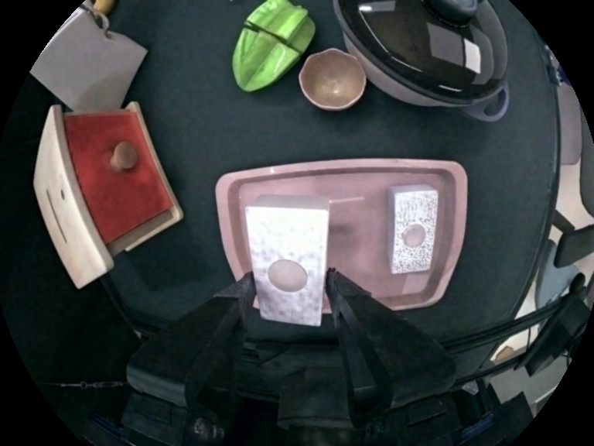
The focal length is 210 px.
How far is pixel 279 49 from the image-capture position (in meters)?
0.106

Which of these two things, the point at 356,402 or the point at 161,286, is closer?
the point at 356,402

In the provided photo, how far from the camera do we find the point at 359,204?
16.8 cm

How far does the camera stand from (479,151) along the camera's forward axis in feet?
0.428

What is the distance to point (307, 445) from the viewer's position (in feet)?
0.488

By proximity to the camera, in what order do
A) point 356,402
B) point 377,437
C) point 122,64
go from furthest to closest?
point 122,64 > point 356,402 > point 377,437

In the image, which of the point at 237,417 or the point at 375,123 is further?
the point at 237,417

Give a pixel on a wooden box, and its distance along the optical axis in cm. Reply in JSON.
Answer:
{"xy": [96, 190], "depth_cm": 10.9}

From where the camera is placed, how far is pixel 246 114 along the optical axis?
157mm

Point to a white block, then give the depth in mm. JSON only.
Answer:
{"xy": [289, 242], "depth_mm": 93}

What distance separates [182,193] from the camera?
0.196 metres

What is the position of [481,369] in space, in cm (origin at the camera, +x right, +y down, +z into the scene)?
(38.1, 30.2, 24.0)

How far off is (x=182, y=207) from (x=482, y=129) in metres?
0.303

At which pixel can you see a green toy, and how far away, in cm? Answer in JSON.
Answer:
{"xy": [264, 47], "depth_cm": 10.3}

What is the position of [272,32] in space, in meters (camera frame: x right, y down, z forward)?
(-0.015, -0.118, 0.093)

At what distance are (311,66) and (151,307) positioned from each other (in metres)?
0.418

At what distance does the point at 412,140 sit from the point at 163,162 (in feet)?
0.778

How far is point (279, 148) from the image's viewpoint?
0.164 meters

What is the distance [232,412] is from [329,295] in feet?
0.250

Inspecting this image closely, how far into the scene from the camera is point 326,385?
0.196 m
